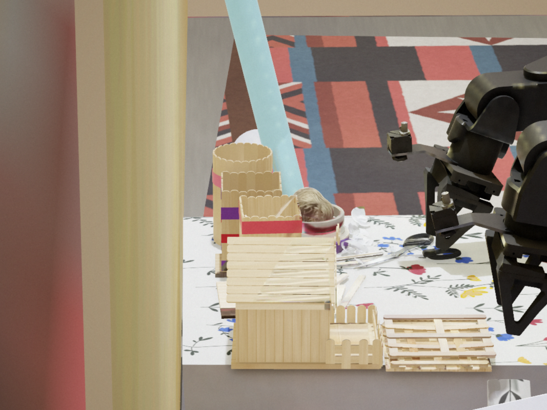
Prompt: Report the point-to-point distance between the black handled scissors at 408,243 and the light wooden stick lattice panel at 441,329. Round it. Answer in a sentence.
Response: It's about 29 cm.

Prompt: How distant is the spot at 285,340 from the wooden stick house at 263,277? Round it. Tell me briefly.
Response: Around 7 cm, point to point.

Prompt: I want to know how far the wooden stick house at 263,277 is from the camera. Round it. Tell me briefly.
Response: Close to 255 cm.

